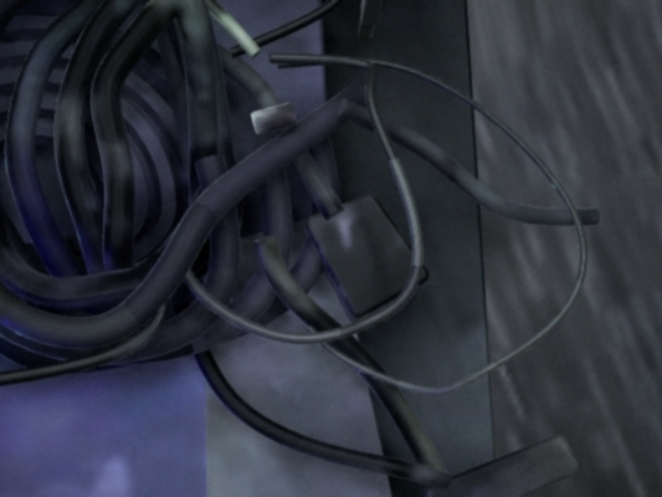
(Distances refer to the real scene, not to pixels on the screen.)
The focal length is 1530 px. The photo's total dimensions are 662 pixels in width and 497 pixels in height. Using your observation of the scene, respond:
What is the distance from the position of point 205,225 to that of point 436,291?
11.6 centimetres

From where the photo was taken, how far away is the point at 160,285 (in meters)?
0.498

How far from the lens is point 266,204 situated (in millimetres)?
538

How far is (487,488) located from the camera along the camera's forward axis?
552 millimetres

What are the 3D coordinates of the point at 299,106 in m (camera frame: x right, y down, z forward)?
(-0.011, -0.053, 0.566)

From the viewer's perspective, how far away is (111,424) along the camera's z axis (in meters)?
0.543

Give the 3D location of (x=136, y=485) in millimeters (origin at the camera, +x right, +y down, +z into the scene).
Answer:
(-69, 84, 540)

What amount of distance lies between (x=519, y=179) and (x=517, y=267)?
94mm

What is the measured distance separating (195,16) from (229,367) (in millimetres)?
125

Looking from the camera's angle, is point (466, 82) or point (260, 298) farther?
point (466, 82)

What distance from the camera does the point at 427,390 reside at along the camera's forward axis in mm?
501

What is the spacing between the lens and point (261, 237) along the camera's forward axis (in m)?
0.556

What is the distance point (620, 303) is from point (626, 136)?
0.590 ft

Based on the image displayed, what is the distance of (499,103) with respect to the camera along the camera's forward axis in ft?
5.308

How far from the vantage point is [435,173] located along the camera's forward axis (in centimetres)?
59.1

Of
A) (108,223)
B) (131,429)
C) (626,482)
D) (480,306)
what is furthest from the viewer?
(626,482)

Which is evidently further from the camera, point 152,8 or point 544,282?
point 544,282

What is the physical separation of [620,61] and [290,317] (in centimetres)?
114.9

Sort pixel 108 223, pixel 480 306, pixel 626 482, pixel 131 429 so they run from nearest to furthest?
pixel 108 223 → pixel 131 429 → pixel 480 306 → pixel 626 482

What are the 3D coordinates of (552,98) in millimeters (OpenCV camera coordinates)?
(234, -159, 1621)

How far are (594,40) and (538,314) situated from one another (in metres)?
0.305

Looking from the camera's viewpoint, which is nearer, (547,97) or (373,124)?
(373,124)

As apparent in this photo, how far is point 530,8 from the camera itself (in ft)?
5.381
